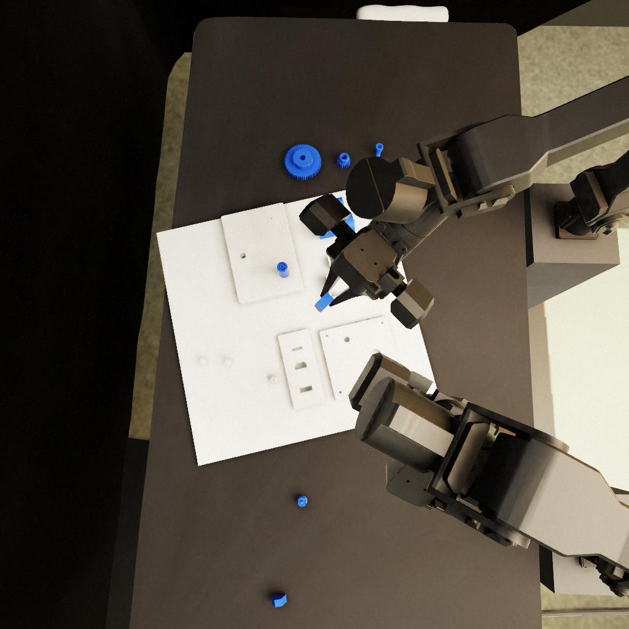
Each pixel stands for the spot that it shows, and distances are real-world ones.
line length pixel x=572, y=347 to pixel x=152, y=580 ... 111 centimetres.
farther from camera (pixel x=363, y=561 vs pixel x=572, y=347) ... Pixel x=572, y=347.
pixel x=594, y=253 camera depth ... 81 centimetres.
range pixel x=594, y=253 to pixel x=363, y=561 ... 61 centimetres.
